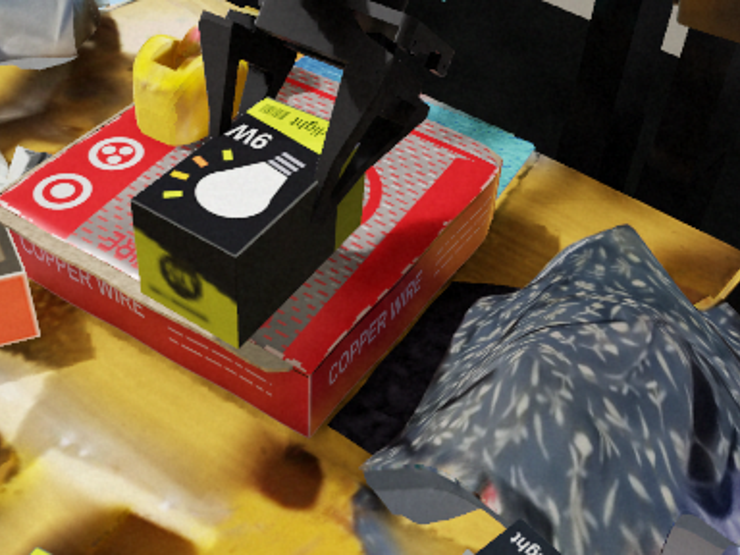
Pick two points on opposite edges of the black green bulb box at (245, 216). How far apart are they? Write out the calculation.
Physical size ≈ 8.1 cm
Edge pixels: (186, 158), (308, 277)
Size in pixels = √((308 - 186)² + (277 - 158)²) = 170 px
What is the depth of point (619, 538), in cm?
44.0
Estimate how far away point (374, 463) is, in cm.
50.0
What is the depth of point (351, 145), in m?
0.45
